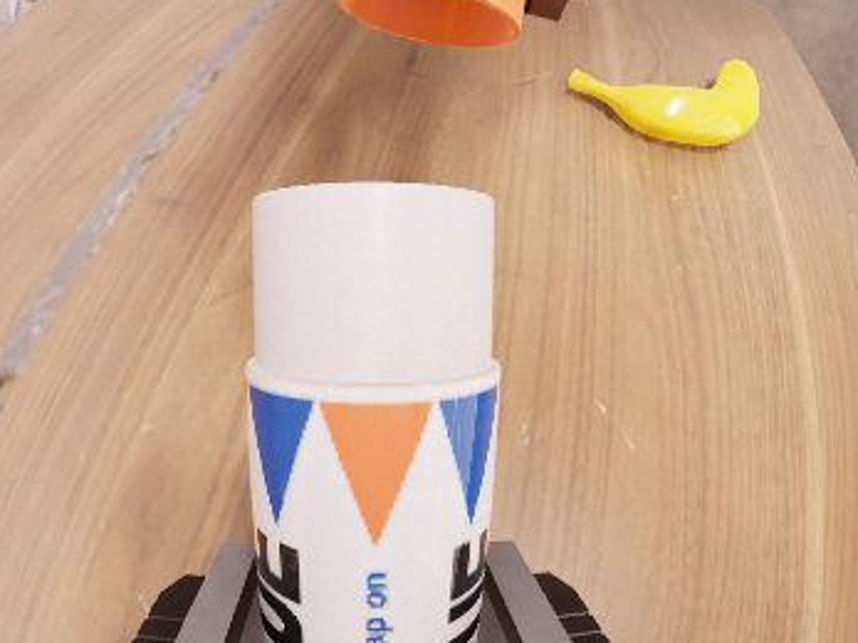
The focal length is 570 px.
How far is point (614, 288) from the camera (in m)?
0.234
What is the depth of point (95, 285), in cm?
23.7
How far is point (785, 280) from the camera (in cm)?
23.9
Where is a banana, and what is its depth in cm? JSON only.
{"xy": [678, 107], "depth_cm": 26.2}
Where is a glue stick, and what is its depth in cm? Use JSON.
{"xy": [372, 387], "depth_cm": 4.7}
